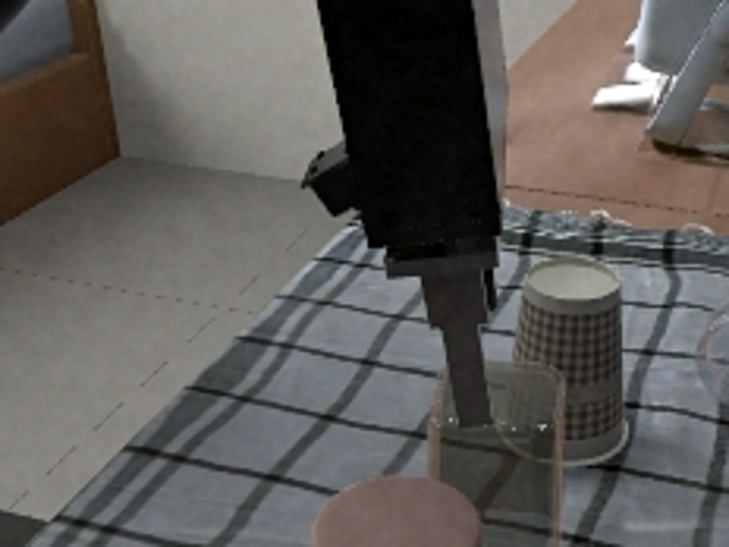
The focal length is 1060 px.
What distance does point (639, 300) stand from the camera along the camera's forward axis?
0.710 meters

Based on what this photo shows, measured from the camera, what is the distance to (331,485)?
0.546 meters

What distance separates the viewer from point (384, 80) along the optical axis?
313mm

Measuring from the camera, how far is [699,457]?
0.553 m

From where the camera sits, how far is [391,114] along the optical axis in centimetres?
31.7

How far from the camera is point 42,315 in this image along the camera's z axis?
2.278 m

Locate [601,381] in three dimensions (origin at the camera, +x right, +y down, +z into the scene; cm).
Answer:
(12.4, 5.6, 53.5)

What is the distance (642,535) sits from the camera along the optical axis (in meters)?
0.499

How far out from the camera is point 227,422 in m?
0.601

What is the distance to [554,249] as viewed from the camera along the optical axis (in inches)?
30.92
